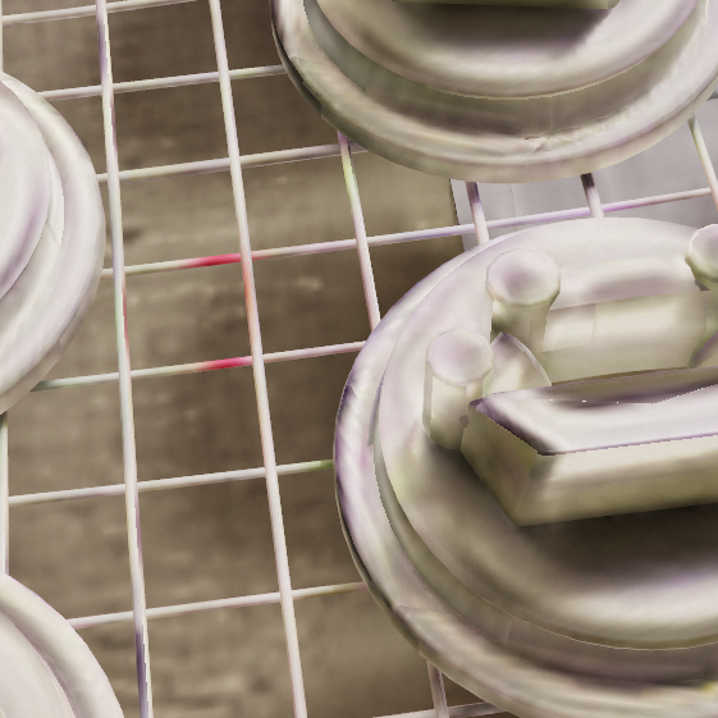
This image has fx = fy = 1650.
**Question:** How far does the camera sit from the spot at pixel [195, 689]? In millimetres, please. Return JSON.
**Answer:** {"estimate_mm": 242}

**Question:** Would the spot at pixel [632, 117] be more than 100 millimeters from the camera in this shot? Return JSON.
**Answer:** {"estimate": true}

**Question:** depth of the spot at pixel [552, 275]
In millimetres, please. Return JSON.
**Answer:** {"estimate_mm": 178}

